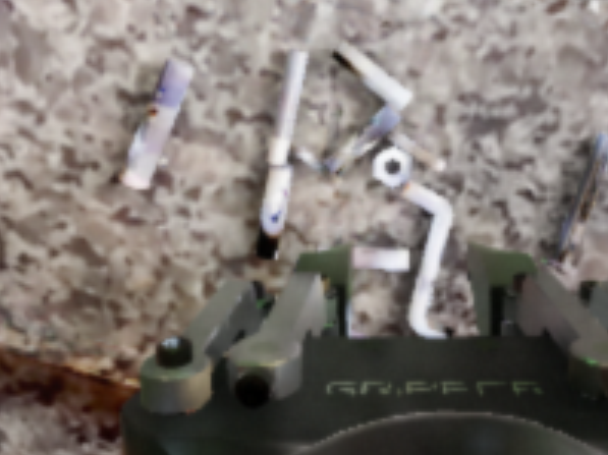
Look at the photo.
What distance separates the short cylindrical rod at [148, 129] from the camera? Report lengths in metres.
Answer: Roughly 0.268 m from the viewpoint.
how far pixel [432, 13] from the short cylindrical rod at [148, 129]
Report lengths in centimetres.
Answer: About 10.2 cm.
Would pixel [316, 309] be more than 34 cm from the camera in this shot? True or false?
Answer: False
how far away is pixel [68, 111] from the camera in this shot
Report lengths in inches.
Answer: 11.0 in from the camera.
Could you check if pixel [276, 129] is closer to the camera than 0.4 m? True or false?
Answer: True
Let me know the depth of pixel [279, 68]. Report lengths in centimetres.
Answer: The depth is 26.9 cm.
